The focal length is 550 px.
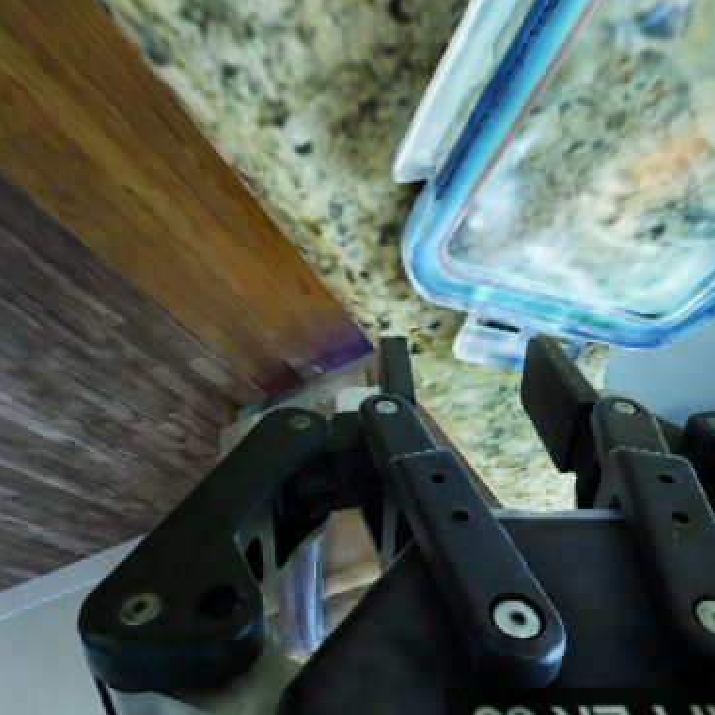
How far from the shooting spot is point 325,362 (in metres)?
1.68

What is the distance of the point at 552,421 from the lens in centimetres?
13.8

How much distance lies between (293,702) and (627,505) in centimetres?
5.9

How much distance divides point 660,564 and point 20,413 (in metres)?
1.90

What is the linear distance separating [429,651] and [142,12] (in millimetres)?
165

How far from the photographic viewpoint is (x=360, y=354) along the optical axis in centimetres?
167.0

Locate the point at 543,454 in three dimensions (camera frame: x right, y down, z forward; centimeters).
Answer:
(12.7, 6.7, 37.1)

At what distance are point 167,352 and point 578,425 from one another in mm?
1538

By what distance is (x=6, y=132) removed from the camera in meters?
1.05

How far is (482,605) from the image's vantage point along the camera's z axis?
2.60 inches

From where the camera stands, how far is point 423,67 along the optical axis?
16.9 cm

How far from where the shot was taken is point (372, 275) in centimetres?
22.9

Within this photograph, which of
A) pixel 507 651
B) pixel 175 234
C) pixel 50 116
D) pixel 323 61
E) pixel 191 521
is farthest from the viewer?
pixel 175 234

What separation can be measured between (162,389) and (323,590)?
2.641 ft

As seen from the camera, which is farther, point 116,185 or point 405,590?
point 116,185

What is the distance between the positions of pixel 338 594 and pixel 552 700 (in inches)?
49.10

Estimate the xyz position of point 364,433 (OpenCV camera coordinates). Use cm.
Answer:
(0.1, 1.6, 11.2)

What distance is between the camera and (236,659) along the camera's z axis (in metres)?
0.07

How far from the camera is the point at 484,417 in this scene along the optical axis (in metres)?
0.32

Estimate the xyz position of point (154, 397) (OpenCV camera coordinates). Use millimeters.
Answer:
(-618, 125, 1690)

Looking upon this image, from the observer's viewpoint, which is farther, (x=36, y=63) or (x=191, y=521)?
(x=36, y=63)

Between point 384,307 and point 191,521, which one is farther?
point 384,307

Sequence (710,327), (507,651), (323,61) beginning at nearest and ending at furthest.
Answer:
(507,651) < (323,61) < (710,327)
